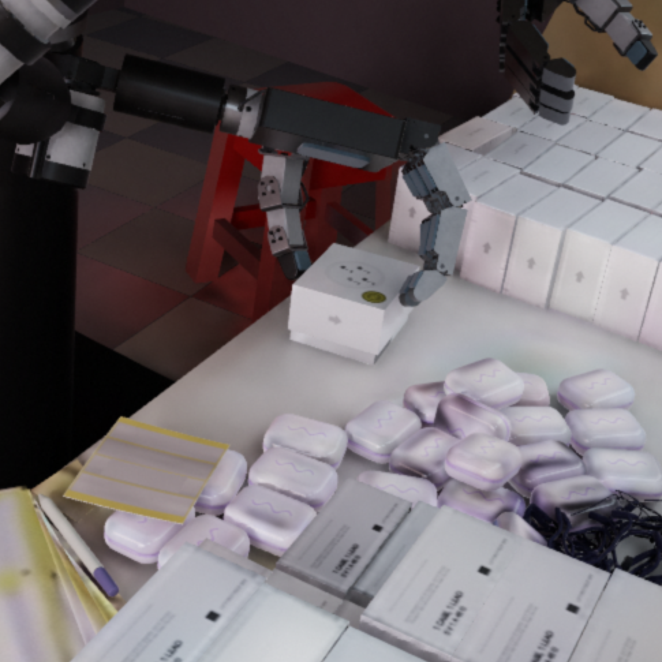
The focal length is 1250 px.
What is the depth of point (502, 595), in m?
0.61
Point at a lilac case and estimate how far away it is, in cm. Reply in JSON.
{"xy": [489, 472], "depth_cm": 92.3}
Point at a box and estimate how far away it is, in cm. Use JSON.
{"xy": [333, 533], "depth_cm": 77.8}
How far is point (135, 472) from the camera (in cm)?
91.2
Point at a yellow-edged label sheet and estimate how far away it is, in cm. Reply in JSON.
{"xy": [0, 593], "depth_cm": 81.5}
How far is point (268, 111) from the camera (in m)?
1.04
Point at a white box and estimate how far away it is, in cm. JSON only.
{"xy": [332, 292], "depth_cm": 111.3}
